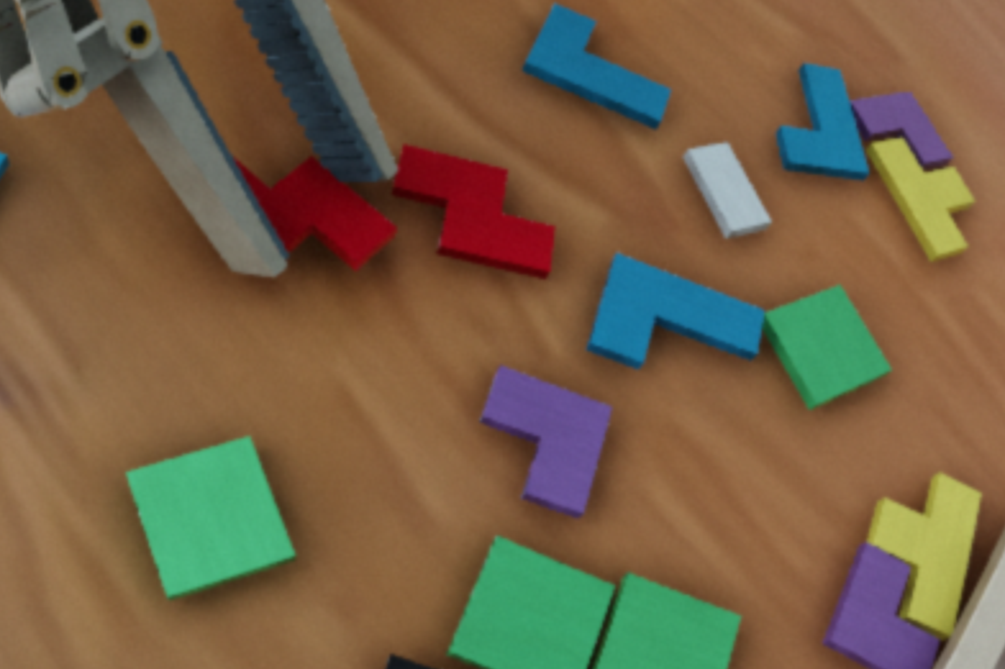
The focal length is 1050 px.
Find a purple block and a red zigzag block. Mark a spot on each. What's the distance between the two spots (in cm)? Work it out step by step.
Purple block: at (570, 475), depth ≈ 24.2 cm
Red zigzag block: at (480, 208), depth ≈ 27.8 cm
Difference across the image ≈ 6.7 cm
Depth difference = 27.8 - 24.2 = 3.6 cm
Total distance = sqrt(difference across the image^2 + depth difference^2) = sqrt(6.7^2 + 3.6^2) = 7.6 cm
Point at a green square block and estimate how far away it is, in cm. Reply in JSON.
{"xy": [214, 526], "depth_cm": 21.0}
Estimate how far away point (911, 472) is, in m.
0.28
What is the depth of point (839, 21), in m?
0.38
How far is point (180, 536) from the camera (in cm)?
20.7
